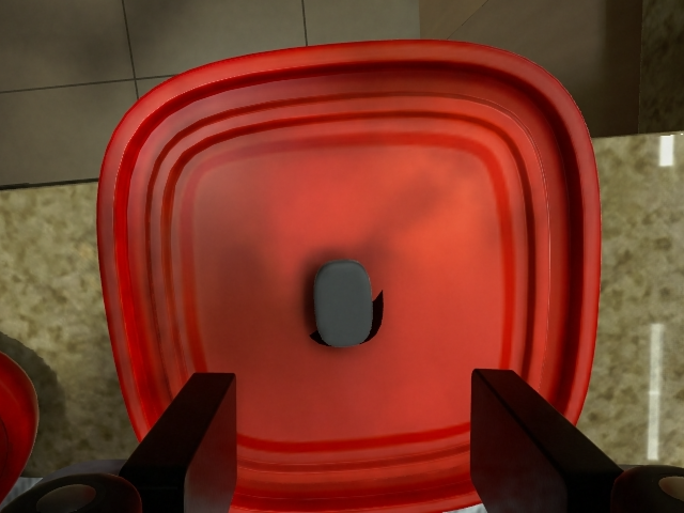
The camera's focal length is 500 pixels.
With depth held fixed, what translation aligns the gripper with the spot at (331, 66) in cm? Roughly is fine. Write numbers in words.
left: zero centimetres / up: eight centimetres
Operator question: is the spot at (244, 332) on the right of the gripper?
no
quick check: the spot at (531, 288) left or right of the tool tip
right
How far in the gripper's pointing direction does the spot at (244, 332) lie beyond the fingertips in cm? Roughly is fine. Write numbers in words.
eight centimetres
